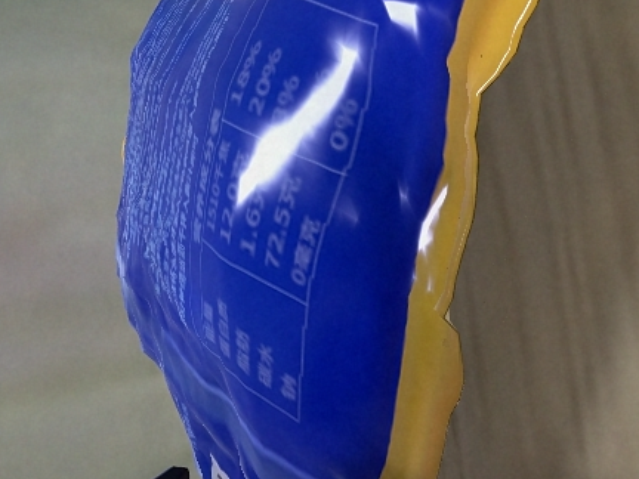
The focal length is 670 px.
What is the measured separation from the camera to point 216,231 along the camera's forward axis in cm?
11.5

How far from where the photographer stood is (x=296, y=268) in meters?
0.104

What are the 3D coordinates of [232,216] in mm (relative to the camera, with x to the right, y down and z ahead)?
(-14, -4, 110)

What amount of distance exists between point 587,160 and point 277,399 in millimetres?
65

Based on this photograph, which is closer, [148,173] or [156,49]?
[148,173]

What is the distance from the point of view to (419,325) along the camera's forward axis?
9.3cm

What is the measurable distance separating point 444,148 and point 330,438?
5.4 centimetres

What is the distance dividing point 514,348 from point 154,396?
1.201ft

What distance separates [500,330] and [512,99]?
1.60 inches

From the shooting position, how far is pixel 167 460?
0.444 m

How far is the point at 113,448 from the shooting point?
0.423m

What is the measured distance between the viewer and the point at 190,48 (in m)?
0.147

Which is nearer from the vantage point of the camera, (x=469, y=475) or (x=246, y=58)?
(x=246, y=58)

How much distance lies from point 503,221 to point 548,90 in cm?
2.4

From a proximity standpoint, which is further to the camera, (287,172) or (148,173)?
(148,173)

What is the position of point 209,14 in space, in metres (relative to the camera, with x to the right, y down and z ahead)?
(-0.024, -0.049, 0.145)

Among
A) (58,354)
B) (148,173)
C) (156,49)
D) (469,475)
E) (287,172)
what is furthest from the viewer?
(58,354)

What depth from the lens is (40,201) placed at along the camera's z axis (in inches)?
16.21

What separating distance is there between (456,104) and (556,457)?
6.2 cm

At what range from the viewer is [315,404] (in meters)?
0.112

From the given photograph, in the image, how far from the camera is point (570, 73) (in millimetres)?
97

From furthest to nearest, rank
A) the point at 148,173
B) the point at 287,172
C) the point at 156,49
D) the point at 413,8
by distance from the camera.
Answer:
the point at 156,49, the point at 148,173, the point at 287,172, the point at 413,8

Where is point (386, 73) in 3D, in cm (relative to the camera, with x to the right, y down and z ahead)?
(0.9, -2.2, 8.7)
